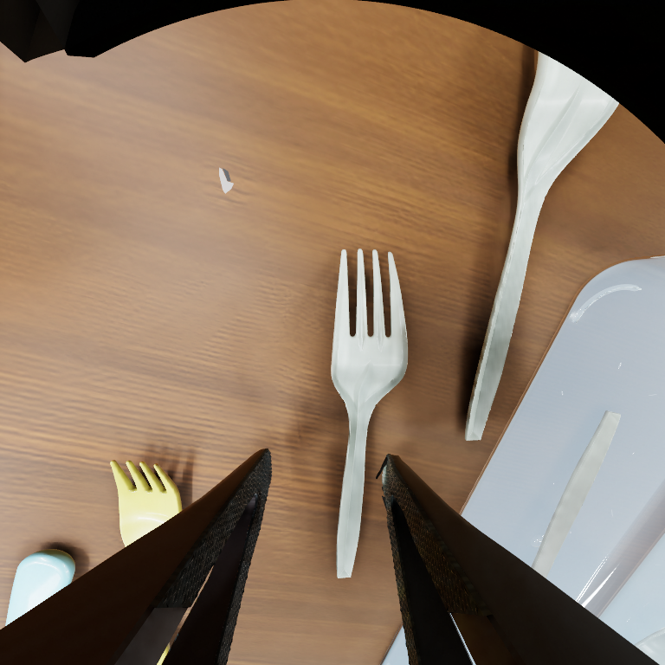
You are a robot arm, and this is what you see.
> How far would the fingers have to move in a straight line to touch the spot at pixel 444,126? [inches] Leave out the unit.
5.2
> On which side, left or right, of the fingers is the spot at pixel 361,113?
right
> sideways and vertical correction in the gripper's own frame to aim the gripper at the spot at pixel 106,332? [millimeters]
left 84; up 53
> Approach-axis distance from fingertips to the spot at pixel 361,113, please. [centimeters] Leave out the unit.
1.8
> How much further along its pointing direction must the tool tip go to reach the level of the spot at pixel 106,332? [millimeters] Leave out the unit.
8
